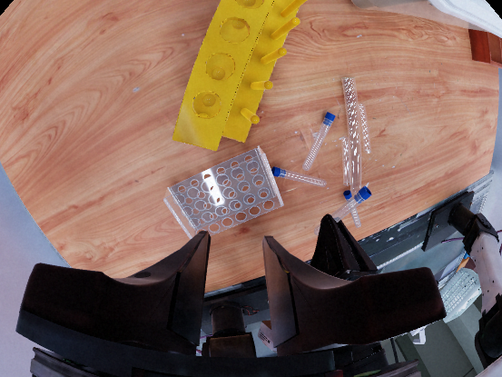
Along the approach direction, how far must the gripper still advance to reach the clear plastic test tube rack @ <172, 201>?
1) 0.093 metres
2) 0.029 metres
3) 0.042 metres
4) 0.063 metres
1)
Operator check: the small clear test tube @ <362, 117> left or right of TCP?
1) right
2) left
1)
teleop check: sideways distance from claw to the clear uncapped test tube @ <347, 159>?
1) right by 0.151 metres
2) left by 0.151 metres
1)
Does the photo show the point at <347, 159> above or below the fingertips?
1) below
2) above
2)
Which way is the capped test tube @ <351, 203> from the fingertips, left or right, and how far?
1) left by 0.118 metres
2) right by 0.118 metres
2)
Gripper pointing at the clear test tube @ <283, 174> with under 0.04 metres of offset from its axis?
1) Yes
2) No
2)
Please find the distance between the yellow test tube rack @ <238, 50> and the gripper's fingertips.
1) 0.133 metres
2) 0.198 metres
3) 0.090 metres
1)
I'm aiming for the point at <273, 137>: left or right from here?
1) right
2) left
1)
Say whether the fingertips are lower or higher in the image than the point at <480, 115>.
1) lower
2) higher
1)
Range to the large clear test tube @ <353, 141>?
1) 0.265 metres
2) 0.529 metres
1)
